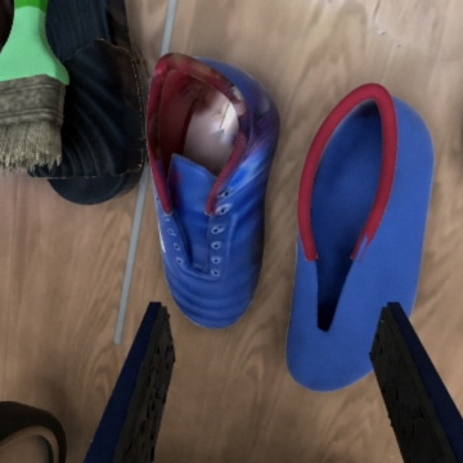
Counting only the direction the gripper points, the blue shoe seen at (355, 198) is ahead of the jaw tips by 6.4 inches.
The TCP must translate sideways to align with the blue sneaker seen at (198, 135), by 2.1 inches left.
Along the tool axis, the blue sneaker seen at (198, 135) sits beyond the tool tip by 8.2 inches.
Distance from the fingertips to the green handled brush seen at (21, 107): 8.6 inches.
